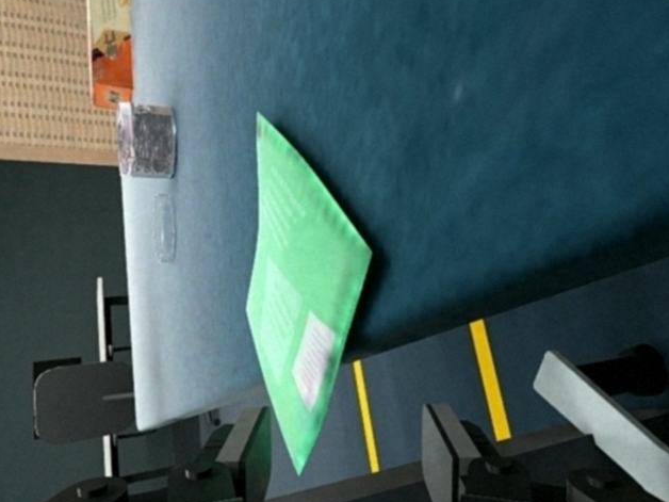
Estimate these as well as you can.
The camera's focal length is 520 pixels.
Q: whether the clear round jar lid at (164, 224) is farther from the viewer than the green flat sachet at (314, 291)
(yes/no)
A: Yes
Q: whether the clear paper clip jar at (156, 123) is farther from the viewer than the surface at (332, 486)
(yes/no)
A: No
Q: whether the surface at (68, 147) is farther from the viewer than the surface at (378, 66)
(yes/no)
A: Yes
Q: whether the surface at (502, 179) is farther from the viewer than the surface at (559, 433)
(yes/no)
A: No
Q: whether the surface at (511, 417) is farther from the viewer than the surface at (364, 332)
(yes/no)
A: Yes
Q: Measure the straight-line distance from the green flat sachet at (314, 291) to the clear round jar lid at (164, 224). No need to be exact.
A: 32 centimetres
